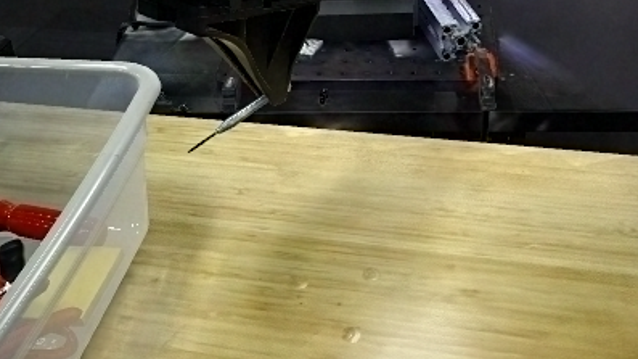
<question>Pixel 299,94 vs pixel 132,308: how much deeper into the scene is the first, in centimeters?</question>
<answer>25.8</answer>
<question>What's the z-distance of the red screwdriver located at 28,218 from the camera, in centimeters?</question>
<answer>70.0</answer>
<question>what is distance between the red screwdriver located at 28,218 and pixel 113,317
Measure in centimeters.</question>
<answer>12.6</answer>
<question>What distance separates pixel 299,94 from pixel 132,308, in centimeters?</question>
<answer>34.0</answer>
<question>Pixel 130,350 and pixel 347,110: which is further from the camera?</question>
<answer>pixel 347,110</answer>
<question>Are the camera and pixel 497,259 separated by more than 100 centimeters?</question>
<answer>no</answer>
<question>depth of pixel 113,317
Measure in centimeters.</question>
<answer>63.9</answer>
